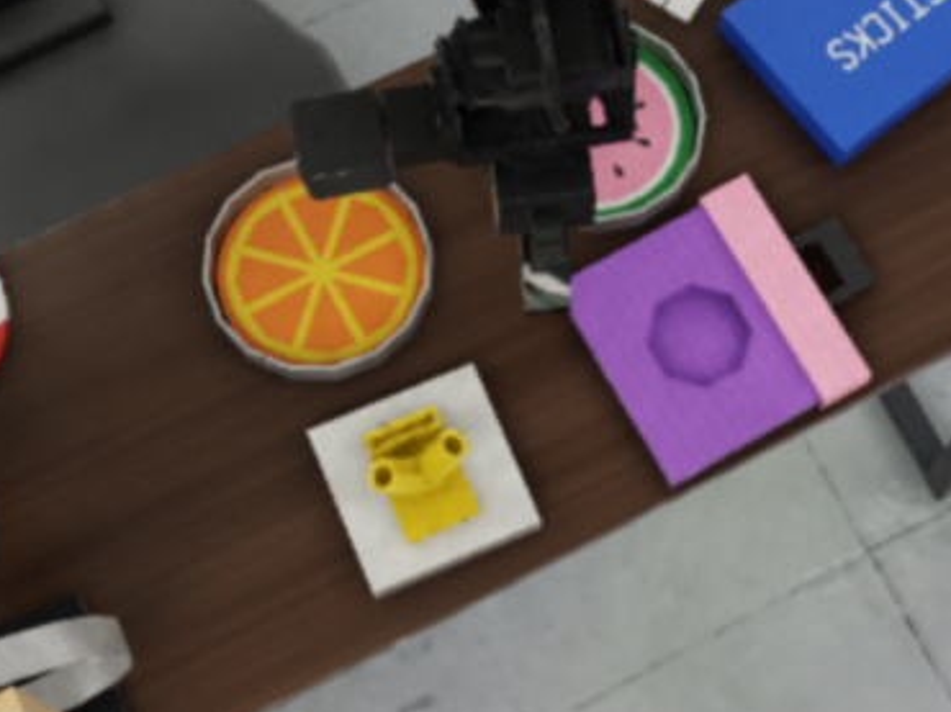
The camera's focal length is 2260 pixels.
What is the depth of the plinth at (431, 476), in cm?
137.3
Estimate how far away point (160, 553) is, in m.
1.387
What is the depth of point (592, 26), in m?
1.130
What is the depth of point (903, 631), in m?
2.321
